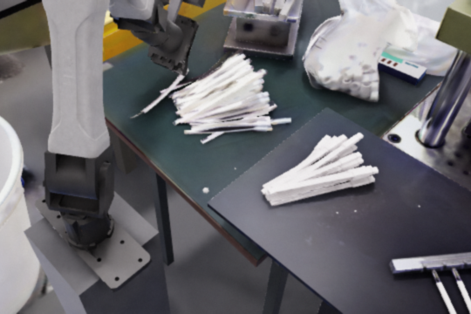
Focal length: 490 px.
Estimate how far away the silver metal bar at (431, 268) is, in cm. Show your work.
Real size ≈ 2.8 cm
Edges: (431, 255), (432, 277)
Size in pixels = √((432 - 431)² + (277 - 255)²) = 22 px
Depth = focal length · real size / size in pixels = 490 · 2.8 / 22 = 62.4 cm
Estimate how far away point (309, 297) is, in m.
1.64
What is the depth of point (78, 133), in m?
0.59
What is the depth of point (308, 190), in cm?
73.5
